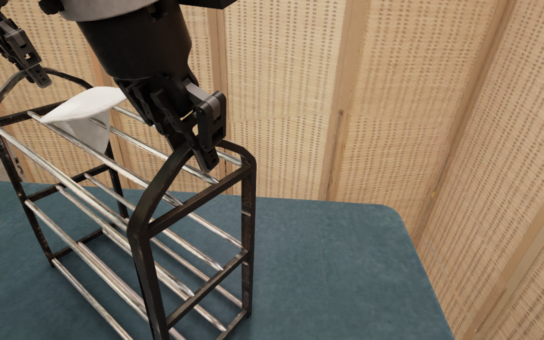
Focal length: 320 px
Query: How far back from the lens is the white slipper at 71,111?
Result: 44.5 cm
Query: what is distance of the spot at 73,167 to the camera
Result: 151.4 cm
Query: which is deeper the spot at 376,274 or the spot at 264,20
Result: the spot at 264,20
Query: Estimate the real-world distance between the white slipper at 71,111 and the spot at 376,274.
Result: 66.4 cm
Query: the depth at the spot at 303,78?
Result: 108.6 cm
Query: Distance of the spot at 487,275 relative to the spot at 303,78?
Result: 93.0 cm
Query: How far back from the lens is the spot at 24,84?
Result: 129.7 cm
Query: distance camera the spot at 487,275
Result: 108.9 cm
